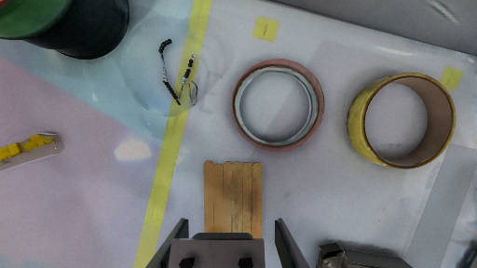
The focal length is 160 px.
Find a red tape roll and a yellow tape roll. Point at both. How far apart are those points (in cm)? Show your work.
Red tape roll: pixel (276, 65), depth: about 13.9 cm
Yellow tape roll: pixel (421, 157), depth: about 14.3 cm
Difference in the image plane: about 15.7 cm
Depth difference = 14.3 - 13.9 = 0.4 cm
Distance = sqrt(difference in the image plane^2 + depth difference^2) = sqrt(15.7^2 + 0.4^2) = 15.7 cm
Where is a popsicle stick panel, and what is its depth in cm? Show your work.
Pixel: (233, 184)
Edge pixels: (204, 198), (261, 199)
Apparent size = sqrt((261 - 204)^2 + (199 - 198)^2) = 57 px
True size: about 5.8 cm
Distance = focal length * true size / apparent size = 160 * 5.8 / 57 = 16.3 cm
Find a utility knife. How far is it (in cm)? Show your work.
Pixel: (7, 161)
Edge pixels: (25, 137), (33, 160)
Apparent size = sqrt((33 - 25)^2 + (160 - 137)^2) = 24 px
True size: about 2.2 cm
Distance = focal length * true size / apparent size = 160 * 2.2 / 24 = 14.7 cm
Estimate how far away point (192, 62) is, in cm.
14.8
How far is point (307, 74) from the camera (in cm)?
13.9
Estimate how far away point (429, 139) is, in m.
0.150
